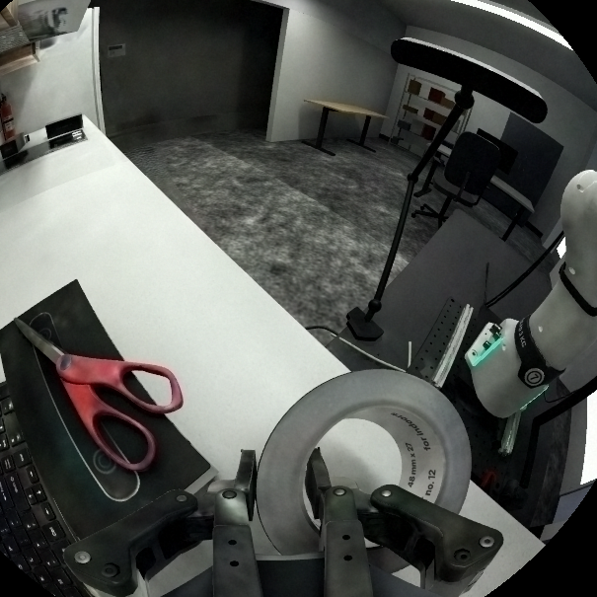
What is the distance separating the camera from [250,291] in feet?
1.03

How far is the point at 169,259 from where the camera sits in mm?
321

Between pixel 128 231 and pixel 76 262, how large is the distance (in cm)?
10.0

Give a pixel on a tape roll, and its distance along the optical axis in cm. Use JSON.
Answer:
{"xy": [425, 431], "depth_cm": 12.3}

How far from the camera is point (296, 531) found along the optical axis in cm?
8.8

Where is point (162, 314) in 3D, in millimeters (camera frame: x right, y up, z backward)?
(-151, -19, -265)

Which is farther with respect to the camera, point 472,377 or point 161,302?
point 472,377

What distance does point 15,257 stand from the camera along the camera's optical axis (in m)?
0.25

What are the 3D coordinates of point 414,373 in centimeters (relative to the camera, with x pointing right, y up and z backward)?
(20.5, -13.2, -42.0)

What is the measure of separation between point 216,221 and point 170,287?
5.610ft

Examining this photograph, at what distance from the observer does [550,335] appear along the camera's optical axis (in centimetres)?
25.2

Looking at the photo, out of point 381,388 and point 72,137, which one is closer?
point 381,388

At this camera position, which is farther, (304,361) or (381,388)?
(304,361)

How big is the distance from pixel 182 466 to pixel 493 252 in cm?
120.0

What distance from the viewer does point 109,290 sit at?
0.871ft

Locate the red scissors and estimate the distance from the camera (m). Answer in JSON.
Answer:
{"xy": [83, 375], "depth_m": 0.124}

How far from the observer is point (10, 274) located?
0.23 m

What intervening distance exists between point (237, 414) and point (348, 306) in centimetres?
136.5

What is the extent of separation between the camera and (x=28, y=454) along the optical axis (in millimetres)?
113
